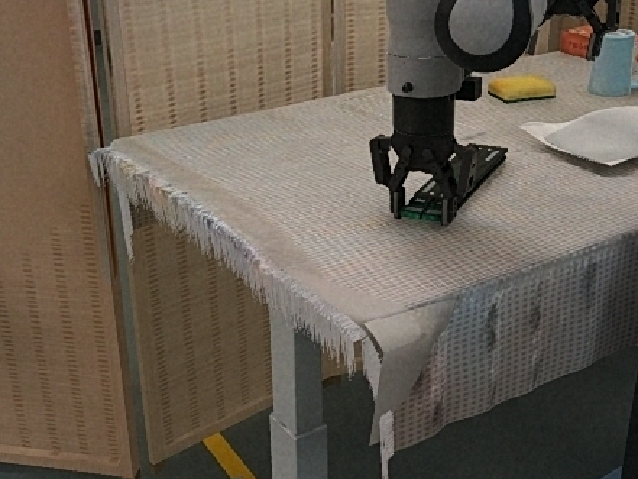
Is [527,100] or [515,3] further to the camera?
[527,100]

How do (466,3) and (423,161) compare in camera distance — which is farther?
(423,161)

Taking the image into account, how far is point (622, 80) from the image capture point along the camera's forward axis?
1681mm

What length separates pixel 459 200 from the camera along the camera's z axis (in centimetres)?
122.2

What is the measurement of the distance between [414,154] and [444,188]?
0.185ft

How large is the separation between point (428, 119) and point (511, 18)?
0.19 m

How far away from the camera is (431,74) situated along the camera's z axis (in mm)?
1079

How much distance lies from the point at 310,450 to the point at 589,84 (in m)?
0.83

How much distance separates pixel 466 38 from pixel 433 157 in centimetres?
20.6

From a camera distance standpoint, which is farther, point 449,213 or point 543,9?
point 449,213

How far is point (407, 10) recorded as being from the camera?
1.06 meters

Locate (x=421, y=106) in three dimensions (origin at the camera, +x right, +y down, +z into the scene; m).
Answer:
(0.120, -0.155, 1.101)

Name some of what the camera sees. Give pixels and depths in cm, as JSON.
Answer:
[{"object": "yellow sponge", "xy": [511, 93], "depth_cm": 165.6}, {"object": "pale grey package", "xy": [601, 128], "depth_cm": 143.6}]

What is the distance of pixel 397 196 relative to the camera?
1.19m

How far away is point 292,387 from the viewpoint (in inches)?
54.68

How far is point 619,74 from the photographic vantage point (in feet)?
5.50

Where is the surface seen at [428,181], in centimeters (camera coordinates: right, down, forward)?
(14.9, -7.8, 128.0)

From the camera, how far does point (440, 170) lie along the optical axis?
114.2 centimetres
